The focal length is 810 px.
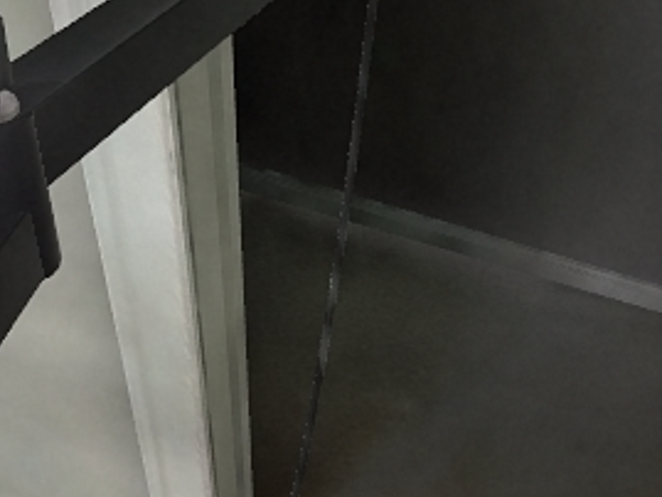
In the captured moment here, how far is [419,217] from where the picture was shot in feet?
7.37

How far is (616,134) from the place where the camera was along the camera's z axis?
6.237 ft

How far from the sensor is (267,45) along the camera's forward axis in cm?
214.9

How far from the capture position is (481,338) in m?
1.99

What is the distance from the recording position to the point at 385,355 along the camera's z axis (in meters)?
1.93

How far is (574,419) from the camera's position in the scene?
179.1 cm

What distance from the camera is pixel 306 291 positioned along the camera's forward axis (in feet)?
6.87

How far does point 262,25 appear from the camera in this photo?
6.967ft

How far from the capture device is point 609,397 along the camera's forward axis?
72.80 inches
